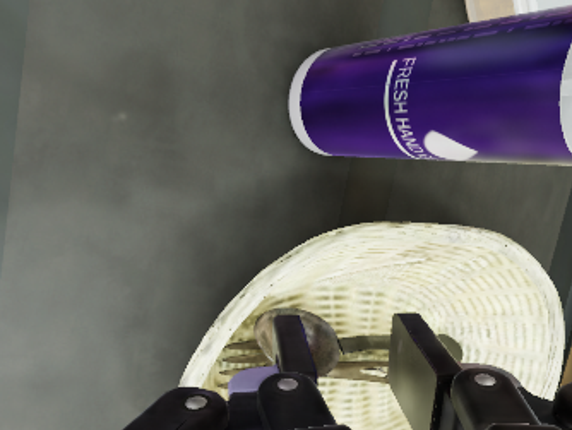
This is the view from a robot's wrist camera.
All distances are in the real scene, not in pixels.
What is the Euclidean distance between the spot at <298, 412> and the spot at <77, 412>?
The straight-line distance between the spot at <298, 412> and the spot at <77, 412> is 17.1 cm.

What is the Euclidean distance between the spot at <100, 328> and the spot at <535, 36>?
The straight-line distance between the spot at <100, 328> and the spot at <535, 36> is 18.5 cm.

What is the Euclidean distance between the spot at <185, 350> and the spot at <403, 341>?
The straight-line distance between the spot at <185, 350> and the spot at <403, 341> is 14.4 cm.

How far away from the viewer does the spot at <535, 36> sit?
The spot at <535, 36> has a depth from the camera of 19.8 cm.

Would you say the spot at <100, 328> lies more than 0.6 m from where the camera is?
nope

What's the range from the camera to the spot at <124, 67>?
The distance between the lens and the spot at <124, 67> is 24.8 cm.

